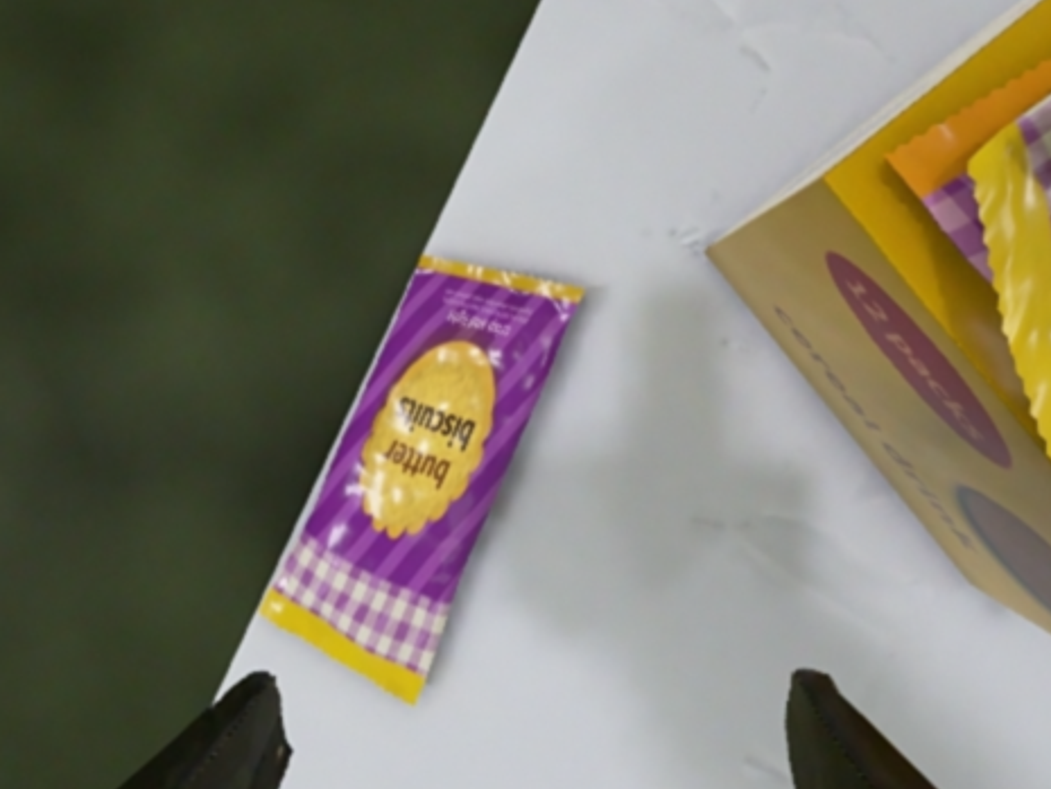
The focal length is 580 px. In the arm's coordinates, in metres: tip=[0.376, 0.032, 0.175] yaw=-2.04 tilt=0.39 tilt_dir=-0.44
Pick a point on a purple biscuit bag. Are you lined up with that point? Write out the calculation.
Purple biscuit bag: at (405, 475)
Spot straight below the gripper: (556, 459)
Gap right in the image ≈ -0.062 m
Gap up in the image ≈ -0.002 m
Image right, in the arm's axes = (cos(yaw), sin(yaw)) = (cos(-2.04), sin(-2.04)) = (-0.452, -0.892)
Image up, in the arm's axes = (-sin(yaw), cos(yaw)) = (0.892, -0.452)
Move = gap right * image right + gap up * image up = -0.062 * (-0.452, -0.892) + (-0.002) * (0.892, -0.452) = (0.026, 0.056) m
Goal = tip + move = (0.376, 0.032) + (0.026, 0.056) = (0.402, 0.088) m
Distance to move = sqrt(0.026^2 + 0.056^2) = 0.062 m
Lined up (within 0.02 m)? 0.062 >= 0.02, so no
